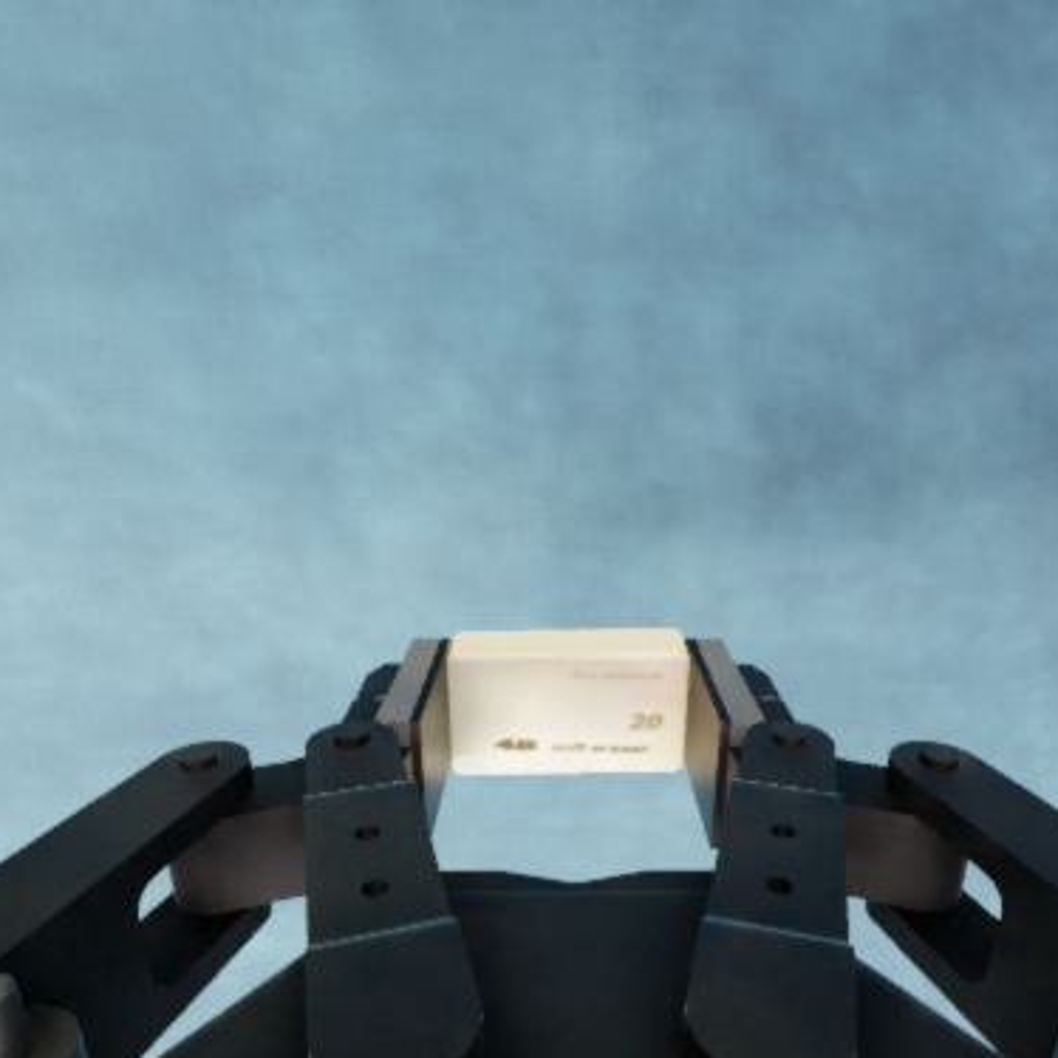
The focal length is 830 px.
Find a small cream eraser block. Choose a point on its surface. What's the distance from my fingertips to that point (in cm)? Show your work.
Where the fingertips would meet: at (568, 696), depth ≈ 15.3 cm
Small cream eraser block: at (547, 722), depth ≈ 15.0 cm
Forward = object depth - fingertip depth = 15.0 - 15.3 = -0.3 cm
Right of the fingertips ≈ -0.4 cm
Down from the fingertips ≈ 0.5 cm
Total distance = √(forward² + right² + down²) = √((-0.3)² + (-0.4)² + 0.5²) = 0.7 cm
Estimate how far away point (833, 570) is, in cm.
23.5
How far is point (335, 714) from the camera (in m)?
0.25
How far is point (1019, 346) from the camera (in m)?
0.21
